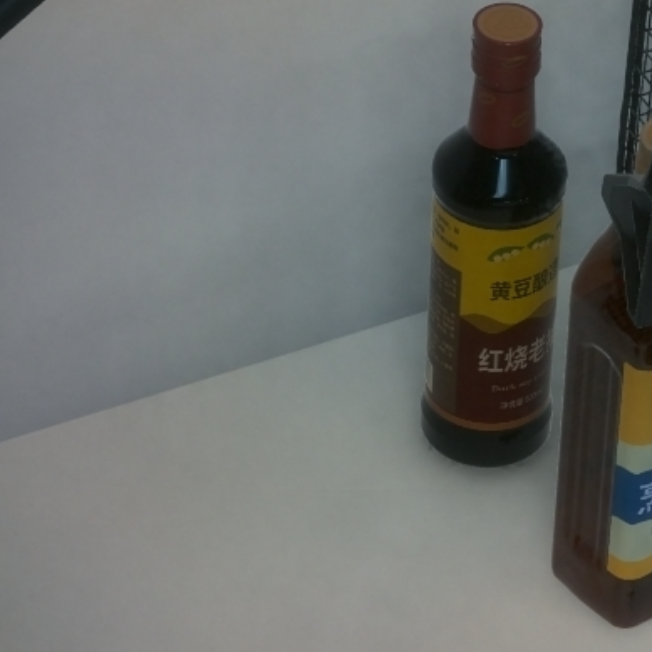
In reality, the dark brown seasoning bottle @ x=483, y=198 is 0.06 metres wide.
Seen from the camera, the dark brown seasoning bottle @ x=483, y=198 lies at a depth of 1.92 metres.
